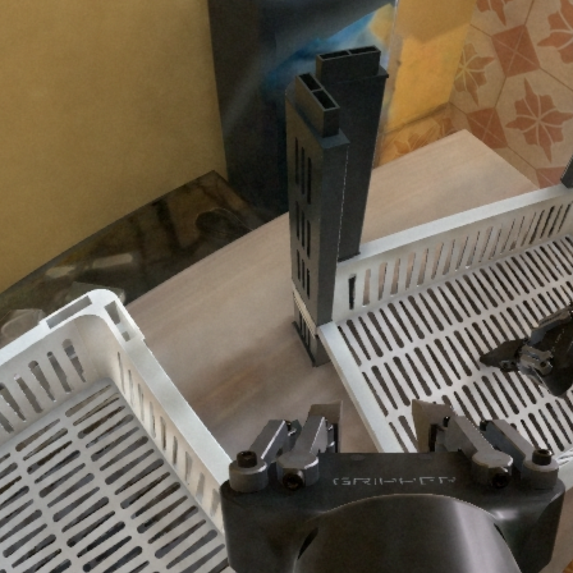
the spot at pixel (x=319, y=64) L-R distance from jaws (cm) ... left: 3.2
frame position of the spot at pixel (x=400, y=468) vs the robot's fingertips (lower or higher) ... lower
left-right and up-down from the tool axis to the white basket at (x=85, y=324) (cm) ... left: 22.8, then up: 2.6
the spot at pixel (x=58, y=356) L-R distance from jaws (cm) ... left: 25.4
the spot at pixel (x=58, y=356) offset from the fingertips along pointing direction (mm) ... 106
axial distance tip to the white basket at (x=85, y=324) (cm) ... 11.3
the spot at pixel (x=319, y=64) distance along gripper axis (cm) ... 4.1
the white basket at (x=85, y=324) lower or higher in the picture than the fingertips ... higher
